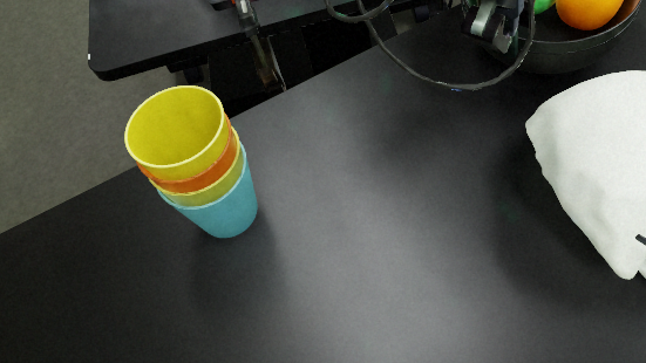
Can the hand, opened 16 cm, get around the yellow cup near x=165, y=124? Answer in JSON.

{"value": true}

Say how far the black bowl near x=537, y=60 is from the yellow cup near x=165, y=124. (in cm) Answer in JSON.

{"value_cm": 33.7}

